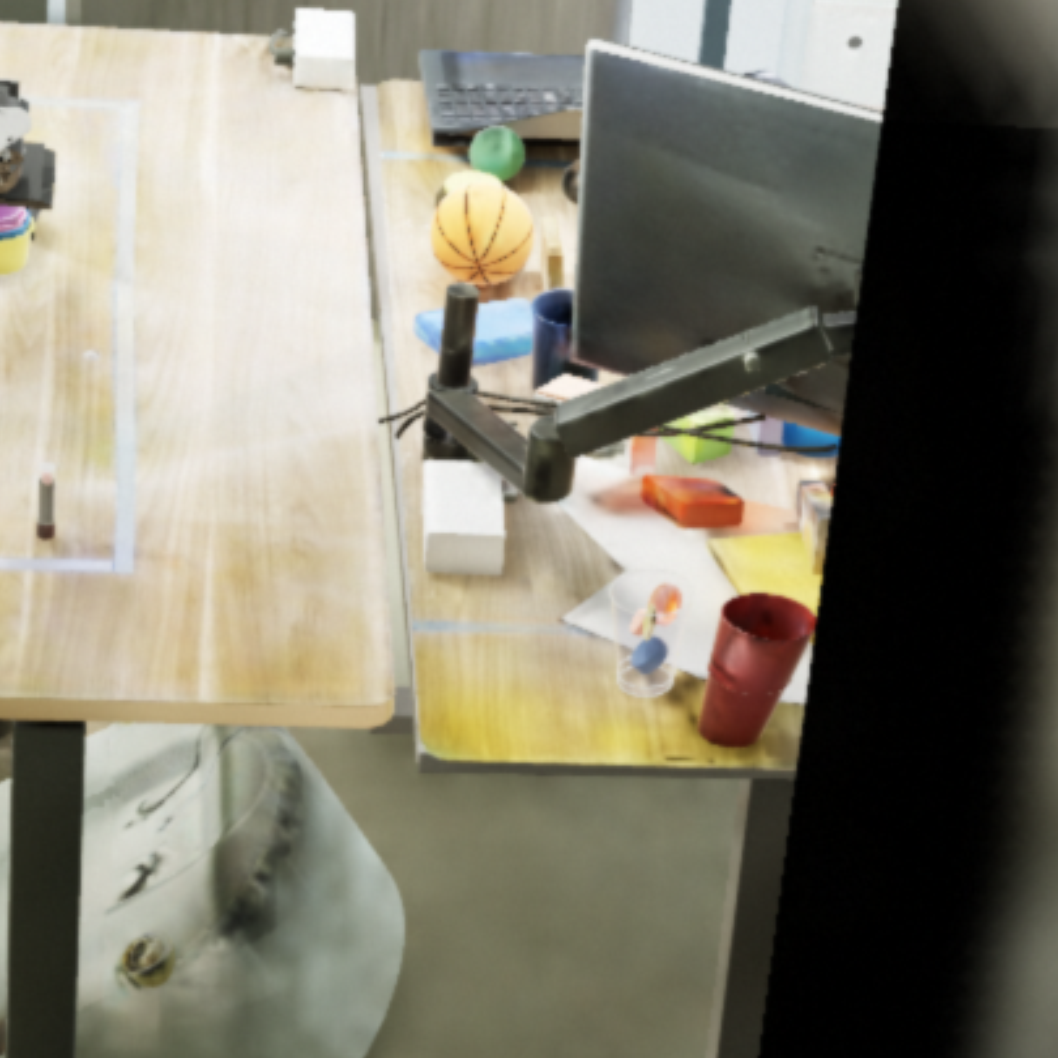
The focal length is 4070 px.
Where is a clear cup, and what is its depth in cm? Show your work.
Position in the image: (643, 628)
Edge pixels: (651, 569), (651, 697)
Apparent size = 697 - 569 = 128 px
True size ≈ 12.3 cm
Distance = focal length · true size / apparent size = 4070 · 12.3 / 128 = 391.1 cm
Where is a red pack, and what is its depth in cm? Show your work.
Position in the image: (706, 510)
Edge pixels: (642, 499), (744, 508)
Apparent size = √((744 - 642)² + (508 - 499)²) = 102 px
True size ≈ 10.8 cm
Distance = focal length · true size / apparent size = 4070 · 10.8 / 102 = 430.9 cm
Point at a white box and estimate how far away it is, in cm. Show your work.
Position in the image: (476, 531)
Edge pixels: (423, 517), (503, 517)
Apparent size = 503 - 423 = 80 px
True size ≈ 8.0 cm
Distance = focal length · true size / apparent size = 4070 · 8.0 / 80 = 407.0 cm
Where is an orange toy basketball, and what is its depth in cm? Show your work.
Position in the image: (487, 225)
Edge pixels: (431, 233), (534, 233)
Apparent size = 534 - 431 = 103 px
True size ≈ 11.6 cm
Distance = focal length · true size / apparent size = 4070 · 11.6 / 103 = 458.4 cm
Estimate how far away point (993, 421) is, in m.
3.626
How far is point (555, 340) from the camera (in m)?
4.330
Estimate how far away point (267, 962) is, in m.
4.567
